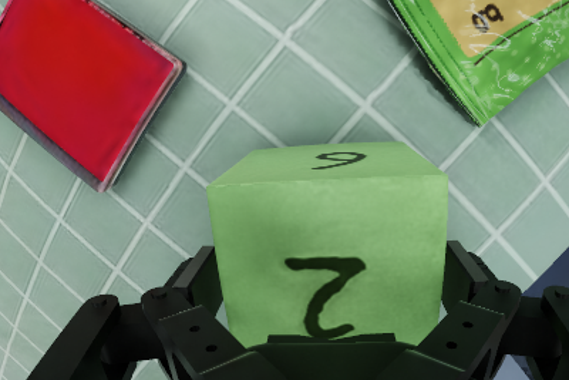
gripper-frame in-plane gripper move to the point at x=128, y=167:
Left: 10.4 centimeters and up: 3.1 centimeters.
the point at x=128, y=167 forward distance from tips along the gripper's axis:
3.5 centimeters.
